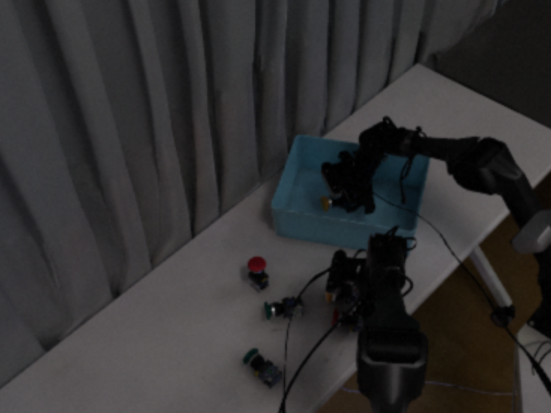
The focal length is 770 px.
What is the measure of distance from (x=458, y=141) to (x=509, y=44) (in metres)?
0.868

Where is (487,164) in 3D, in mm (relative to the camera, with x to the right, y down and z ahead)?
(379, -75, 1373)

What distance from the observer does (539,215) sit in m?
0.980

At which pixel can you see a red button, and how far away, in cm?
(257, 263), 159.0 cm

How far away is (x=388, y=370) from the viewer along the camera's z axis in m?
1.048

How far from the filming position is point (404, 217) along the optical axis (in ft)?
5.759

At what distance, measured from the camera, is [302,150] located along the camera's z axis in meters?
1.836

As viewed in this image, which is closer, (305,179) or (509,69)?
(305,179)

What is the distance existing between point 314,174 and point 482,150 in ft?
1.762

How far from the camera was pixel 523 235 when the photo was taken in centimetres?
95.9

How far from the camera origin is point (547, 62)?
2115 millimetres

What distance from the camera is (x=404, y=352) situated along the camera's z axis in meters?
1.060

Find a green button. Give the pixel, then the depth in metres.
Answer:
(270,376), 1.467 metres

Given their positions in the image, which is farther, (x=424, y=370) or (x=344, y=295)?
(x=344, y=295)

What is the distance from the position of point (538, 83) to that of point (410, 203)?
57.6cm

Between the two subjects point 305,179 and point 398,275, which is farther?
point 305,179

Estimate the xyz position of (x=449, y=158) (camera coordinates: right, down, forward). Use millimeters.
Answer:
(320, -88, 1412)

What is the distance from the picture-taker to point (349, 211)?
176.1 centimetres

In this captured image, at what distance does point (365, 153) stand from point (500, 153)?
31.1 cm
